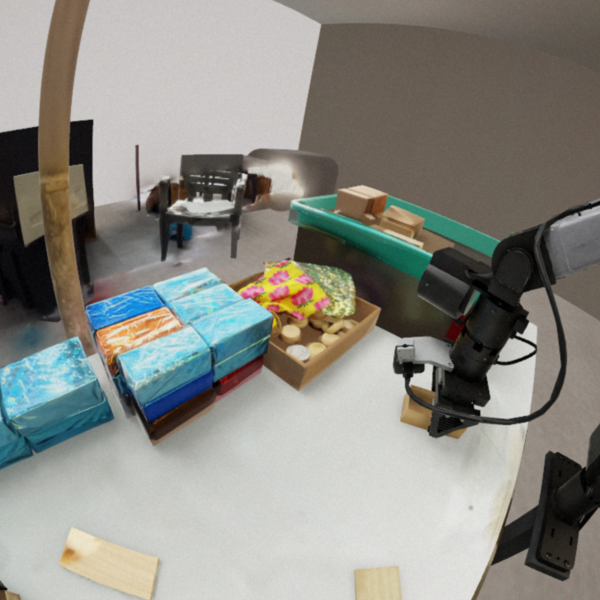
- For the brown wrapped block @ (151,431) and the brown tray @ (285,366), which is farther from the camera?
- The brown tray
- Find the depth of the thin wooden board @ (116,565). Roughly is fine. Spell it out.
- Eighteen centimetres
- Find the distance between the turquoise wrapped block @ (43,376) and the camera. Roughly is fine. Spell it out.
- Twenty-six centimetres
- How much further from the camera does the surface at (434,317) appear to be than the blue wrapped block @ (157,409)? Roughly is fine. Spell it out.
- Twenty-three centimetres
